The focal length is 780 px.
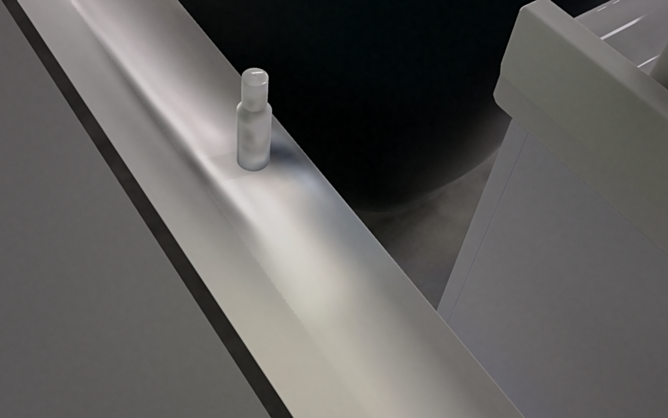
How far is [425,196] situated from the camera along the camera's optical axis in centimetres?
140.6

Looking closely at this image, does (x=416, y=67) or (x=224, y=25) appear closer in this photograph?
(x=416, y=67)

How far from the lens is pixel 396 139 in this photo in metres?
1.13

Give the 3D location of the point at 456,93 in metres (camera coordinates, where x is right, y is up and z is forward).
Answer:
(0.157, 0.149, 1.005)

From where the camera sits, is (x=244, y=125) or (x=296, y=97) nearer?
(x=244, y=125)

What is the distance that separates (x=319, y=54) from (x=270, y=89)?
0.551 feet

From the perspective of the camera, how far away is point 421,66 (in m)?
0.95

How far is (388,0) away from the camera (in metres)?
0.86

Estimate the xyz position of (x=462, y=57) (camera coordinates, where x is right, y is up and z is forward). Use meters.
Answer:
(0.151, 0.179, 0.924)

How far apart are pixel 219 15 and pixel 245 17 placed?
0.08 meters

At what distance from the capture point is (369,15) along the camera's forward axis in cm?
89.5

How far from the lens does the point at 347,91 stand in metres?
1.05

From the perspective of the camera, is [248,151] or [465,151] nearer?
[248,151]

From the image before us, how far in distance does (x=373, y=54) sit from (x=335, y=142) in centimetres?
24.3

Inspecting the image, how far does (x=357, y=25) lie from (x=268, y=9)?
0.492 ft

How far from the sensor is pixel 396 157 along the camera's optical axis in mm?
1184

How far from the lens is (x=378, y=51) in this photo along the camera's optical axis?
0.95 m
